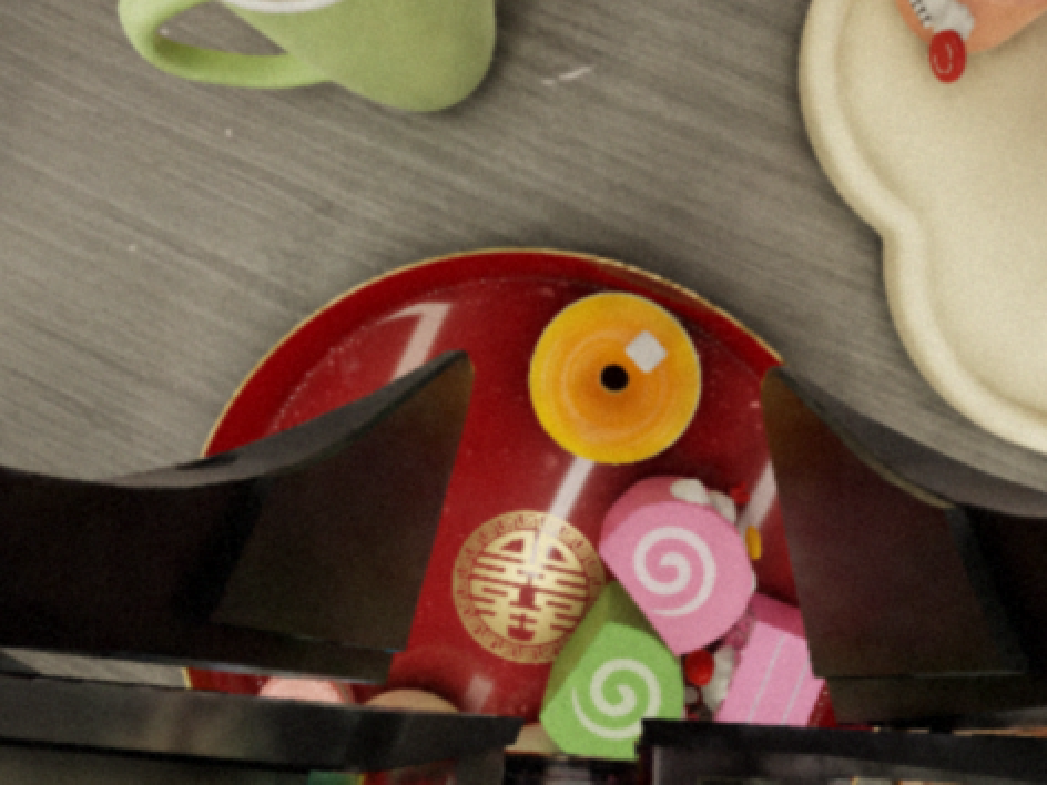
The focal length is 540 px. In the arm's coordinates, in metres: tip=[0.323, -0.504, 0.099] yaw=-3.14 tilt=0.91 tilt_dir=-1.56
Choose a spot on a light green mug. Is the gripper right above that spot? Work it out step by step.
Light green mug: at (382, 27)
Where the gripper would land: (621, 343)
Error right in the picture: about -0.071 m
Error up in the picture: about 0.094 m
Picture right, in the arm's axes = (cos(yaw), sin(yaw)) = (cos(-3.14), sin(-3.14)) = (-1.000, -0.002)
Picture up, in the arm's axes = (-sin(yaw), cos(yaw)) = (0.002, -1.000)
Move = error right * picture right + error up * picture up = -0.071 * (-1.000, -0.002) + 0.094 * (0.002, -1.000) = (0.071, -0.094) m
Target = tip + move = (0.323, -0.504) + (0.071, -0.094) = (0.394, -0.598) m
Length of the move = sqrt(0.071^2 + (-0.094)^2) = 0.118 m
Lined up (within 0.02 m)? 0.118 >= 0.02, so no
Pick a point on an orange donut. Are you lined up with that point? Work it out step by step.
Orange donut: at (602, 433)
Where the gripper would land: (621, 343)
Error right in the picture: about -0.006 m
Error up in the picture: about -0.035 m
Picture right, in the arm's axes = (cos(yaw), sin(yaw)) = (cos(-3.14), sin(-3.14)) = (-1.000, -0.002)
Picture up, in the arm's axes = (-sin(yaw), cos(yaw)) = (0.002, -1.000)
Move = error right * picture right + error up * picture up = -0.006 * (-1.000, -0.002) + (-0.035) * (0.002, -1.000) = (0.006, 0.035) m
Target = tip + move = (0.323, -0.504) + (0.006, 0.035) = (0.329, -0.469) m
Length of the move = sqrt(0.006^2 + 0.035^2) = 0.036 m
Lined up (within 0.02 m)? 0.036 >= 0.02, so no
